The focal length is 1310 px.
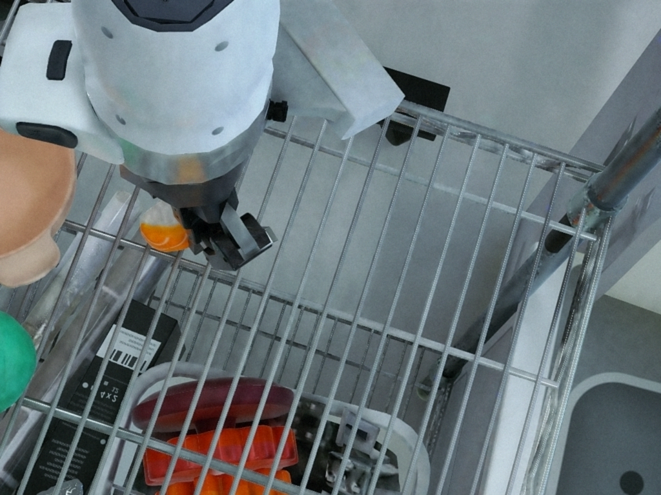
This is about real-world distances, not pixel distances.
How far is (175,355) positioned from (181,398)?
359mm

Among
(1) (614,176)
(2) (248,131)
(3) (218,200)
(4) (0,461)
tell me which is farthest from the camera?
(4) (0,461)

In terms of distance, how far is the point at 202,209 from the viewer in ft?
2.344

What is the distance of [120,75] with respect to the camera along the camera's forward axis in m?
0.530

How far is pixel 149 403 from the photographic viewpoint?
1.183 metres

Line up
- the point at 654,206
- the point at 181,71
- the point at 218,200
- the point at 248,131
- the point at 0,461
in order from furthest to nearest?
the point at 0,461 → the point at 654,206 → the point at 218,200 → the point at 248,131 → the point at 181,71

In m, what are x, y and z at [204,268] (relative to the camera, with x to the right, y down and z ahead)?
(-0.080, 0.013, 0.836)

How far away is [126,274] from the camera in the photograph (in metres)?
1.373

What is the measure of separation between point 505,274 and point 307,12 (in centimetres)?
95.7

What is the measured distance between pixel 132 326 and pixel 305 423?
19.7cm

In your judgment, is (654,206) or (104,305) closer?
(654,206)

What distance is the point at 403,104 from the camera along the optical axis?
876mm

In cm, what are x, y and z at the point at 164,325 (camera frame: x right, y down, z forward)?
(-16.4, 7.7, 129.5)

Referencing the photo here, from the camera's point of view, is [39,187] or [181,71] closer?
[181,71]

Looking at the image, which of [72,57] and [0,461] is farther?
[0,461]

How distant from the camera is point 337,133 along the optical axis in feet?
2.214

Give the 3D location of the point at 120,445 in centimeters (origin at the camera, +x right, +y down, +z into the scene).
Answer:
(-20.0, 18.8, 124.6)

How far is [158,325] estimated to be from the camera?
4.249ft

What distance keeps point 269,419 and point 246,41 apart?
801mm

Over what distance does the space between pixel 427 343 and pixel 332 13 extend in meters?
0.245

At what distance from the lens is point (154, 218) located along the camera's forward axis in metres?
0.812

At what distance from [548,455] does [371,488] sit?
0.369 ft

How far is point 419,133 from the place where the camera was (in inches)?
61.73
